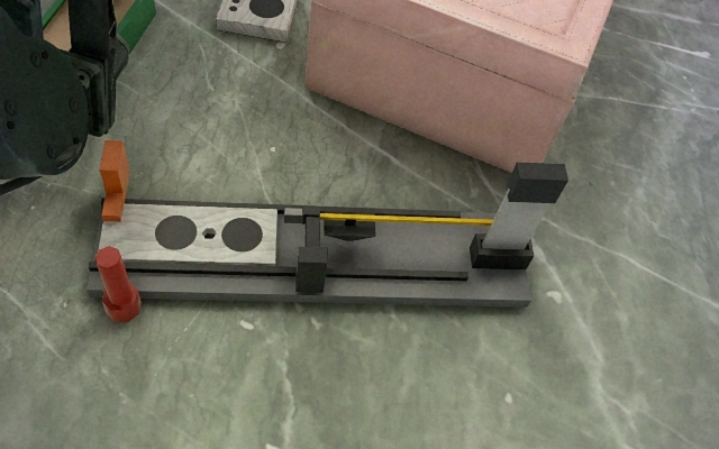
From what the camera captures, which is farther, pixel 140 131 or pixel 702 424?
pixel 140 131

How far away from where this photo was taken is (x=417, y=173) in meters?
0.501

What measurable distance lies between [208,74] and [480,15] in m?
0.201

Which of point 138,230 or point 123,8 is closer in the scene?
point 138,230

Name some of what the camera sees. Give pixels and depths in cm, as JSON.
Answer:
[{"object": "pin", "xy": [124, 293], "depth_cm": 39.8}]

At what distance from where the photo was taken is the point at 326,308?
438 mm

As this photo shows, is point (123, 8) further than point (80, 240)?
Yes

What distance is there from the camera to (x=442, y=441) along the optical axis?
40.3 centimetres

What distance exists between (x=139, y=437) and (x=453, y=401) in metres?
0.168

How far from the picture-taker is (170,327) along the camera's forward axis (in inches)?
16.57

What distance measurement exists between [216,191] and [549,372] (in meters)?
0.231

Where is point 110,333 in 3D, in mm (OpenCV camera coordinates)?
(-138, 61, 415)

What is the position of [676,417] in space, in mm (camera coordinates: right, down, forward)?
(180, 110, 426)

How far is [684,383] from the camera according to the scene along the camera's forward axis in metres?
0.438

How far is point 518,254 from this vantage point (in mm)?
442

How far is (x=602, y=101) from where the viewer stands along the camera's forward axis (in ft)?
1.830

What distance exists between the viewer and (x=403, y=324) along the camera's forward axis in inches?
17.25

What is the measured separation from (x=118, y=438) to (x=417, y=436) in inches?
6.14
